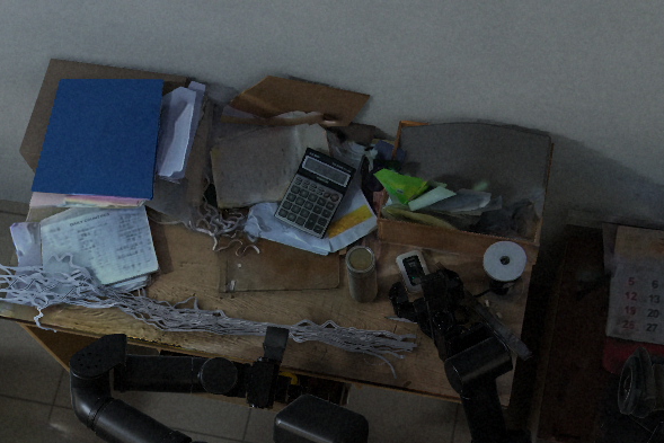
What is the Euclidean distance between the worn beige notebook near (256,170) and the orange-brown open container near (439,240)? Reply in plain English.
Straight line: 0.47 m.
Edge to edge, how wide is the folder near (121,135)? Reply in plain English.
0.34 m wide.
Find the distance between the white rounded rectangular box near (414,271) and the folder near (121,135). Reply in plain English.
That's roughly 0.73 m.
